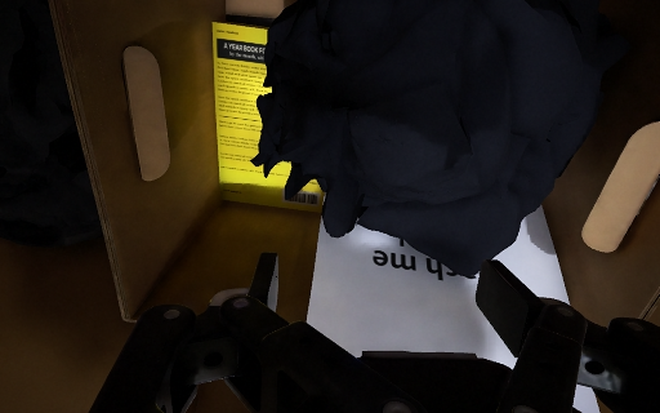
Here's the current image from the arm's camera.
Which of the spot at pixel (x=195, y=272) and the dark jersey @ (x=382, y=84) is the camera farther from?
spot at pixel (x=195, y=272)
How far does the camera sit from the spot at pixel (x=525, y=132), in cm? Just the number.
27.2
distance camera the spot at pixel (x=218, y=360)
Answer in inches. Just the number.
4.2
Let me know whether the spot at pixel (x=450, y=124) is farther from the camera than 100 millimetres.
Yes.
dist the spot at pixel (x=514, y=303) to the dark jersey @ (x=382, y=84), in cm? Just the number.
14.7
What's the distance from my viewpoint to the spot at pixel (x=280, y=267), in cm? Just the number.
38.9
